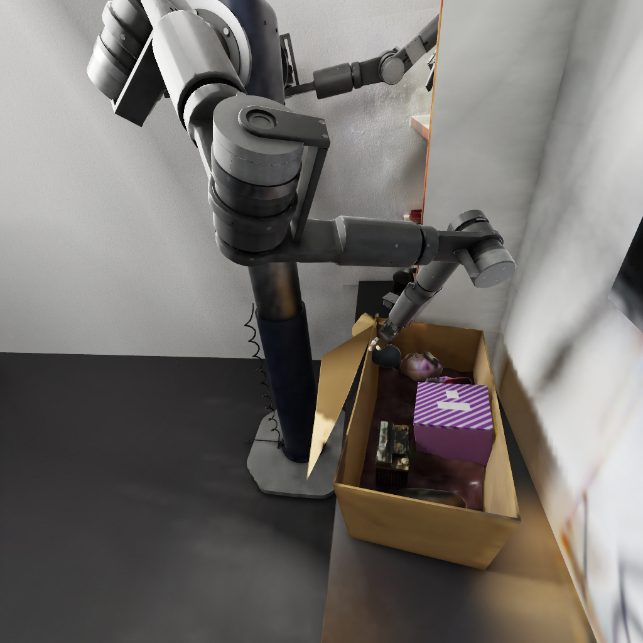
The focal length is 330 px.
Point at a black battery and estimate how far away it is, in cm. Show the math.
Location: (398, 441)
Edge pixels: (390, 486), (395, 425)
Apparent size = sqrt((395 - 390)^2 + (486 - 425)^2) = 61 px
Actual size: about 13.5 cm
Distance = focal length * actual size / apparent size = 330 * 13.5 / 61 = 73.0 cm
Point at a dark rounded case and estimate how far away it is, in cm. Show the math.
Location: (387, 358)
Edge pixels: (371, 356), (400, 356)
Apparent size = 400 - 371 = 29 px
Actual size: about 8.2 cm
Distance = focal length * actual size / apparent size = 330 * 8.2 / 29 = 93.3 cm
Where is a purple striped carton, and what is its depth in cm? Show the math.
Location: (444, 410)
Edge pixels: (451, 459), (455, 384)
Apparent size = sqrt((455 - 451)^2 + (459 - 384)^2) = 75 px
Actual size: about 17.3 cm
Distance = focal length * actual size / apparent size = 330 * 17.3 / 75 = 76.1 cm
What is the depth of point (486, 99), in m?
0.731
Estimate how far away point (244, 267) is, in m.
1.848
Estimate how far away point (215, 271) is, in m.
1.888
